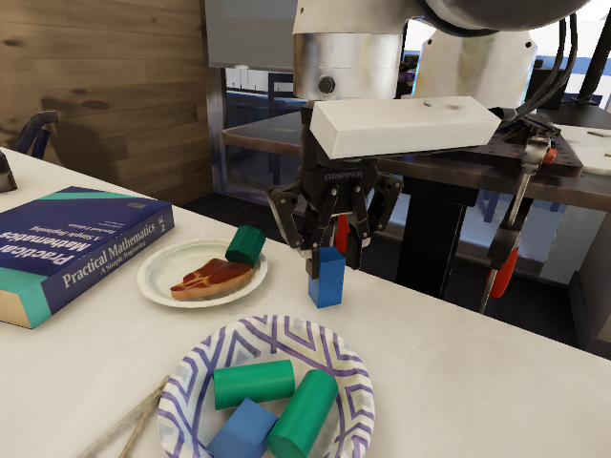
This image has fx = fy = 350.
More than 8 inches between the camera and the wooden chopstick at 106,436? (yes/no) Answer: yes
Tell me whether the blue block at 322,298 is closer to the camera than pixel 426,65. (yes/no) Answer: yes
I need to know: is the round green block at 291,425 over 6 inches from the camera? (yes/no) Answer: yes
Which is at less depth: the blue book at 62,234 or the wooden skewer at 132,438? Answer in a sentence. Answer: In the depth comparison of the blue book at 62,234 and the wooden skewer at 132,438, the closer one is the wooden skewer.
